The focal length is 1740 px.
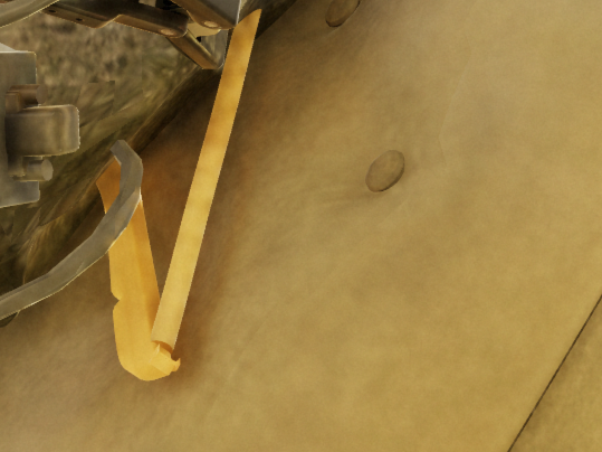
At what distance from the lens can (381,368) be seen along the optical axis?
666 millimetres

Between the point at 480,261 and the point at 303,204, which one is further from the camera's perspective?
the point at 303,204

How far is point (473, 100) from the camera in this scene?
2.296 feet

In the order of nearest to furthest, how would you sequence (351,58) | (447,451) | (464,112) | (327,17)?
1. (447,451)
2. (464,112)
3. (351,58)
4. (327,17)

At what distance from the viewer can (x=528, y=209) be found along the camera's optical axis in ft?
2.226

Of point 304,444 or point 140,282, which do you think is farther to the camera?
point 140,282

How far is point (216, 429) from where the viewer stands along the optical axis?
677 millimetres

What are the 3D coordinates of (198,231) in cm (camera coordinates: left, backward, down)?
(4.3, -73.4, 0.2)

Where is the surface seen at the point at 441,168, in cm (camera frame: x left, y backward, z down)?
(-5.6, -69.6, -2.3)

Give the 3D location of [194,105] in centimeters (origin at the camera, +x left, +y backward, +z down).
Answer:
(5.2, -84.9, -5.8)

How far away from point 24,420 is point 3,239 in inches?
3.46

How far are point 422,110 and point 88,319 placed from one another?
0.679 feet

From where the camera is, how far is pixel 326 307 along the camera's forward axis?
68.2cm

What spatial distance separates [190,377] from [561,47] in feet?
0.652

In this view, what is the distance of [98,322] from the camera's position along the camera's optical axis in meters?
0.817

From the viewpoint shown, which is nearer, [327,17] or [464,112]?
[464,112]

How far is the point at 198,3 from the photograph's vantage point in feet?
1.730

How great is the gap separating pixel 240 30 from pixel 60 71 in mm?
130

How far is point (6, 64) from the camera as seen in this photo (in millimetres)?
424

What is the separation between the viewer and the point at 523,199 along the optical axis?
680 mm

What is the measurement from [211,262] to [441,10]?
0.146m

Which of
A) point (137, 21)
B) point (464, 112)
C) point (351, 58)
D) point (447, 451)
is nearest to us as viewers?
point (137, 21)

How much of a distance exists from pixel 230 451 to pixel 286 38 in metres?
0.245
